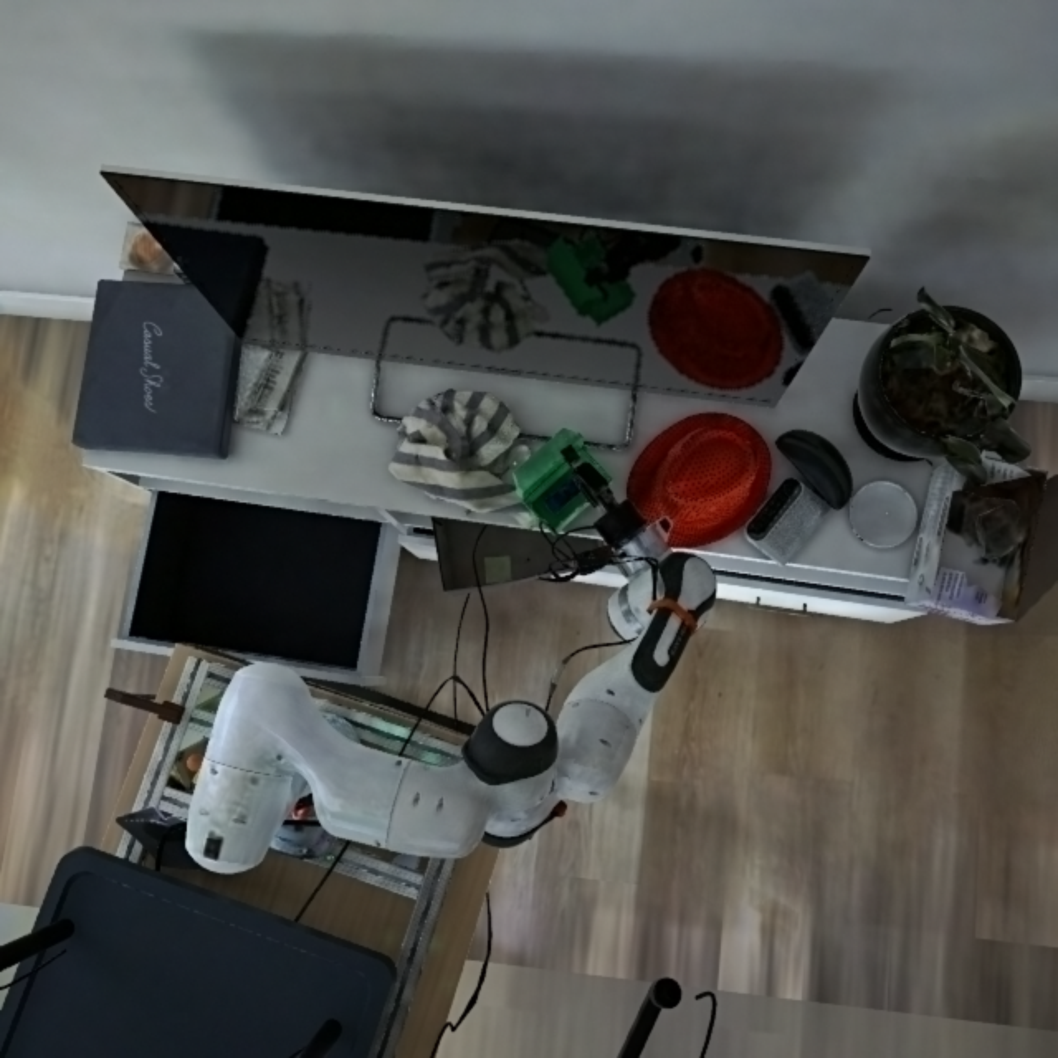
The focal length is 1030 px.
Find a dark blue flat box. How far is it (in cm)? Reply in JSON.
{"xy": [182, 344], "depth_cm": 184.5}
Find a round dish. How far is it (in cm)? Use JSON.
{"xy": [876, 513], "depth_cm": 177.3}
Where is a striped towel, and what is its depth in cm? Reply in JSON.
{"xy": [481, 427], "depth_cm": 178.2}
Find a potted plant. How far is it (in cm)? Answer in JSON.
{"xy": [944, 374], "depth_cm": 157.8}
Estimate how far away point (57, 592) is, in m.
2.45
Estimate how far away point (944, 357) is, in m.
1.52
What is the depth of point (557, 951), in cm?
226.7
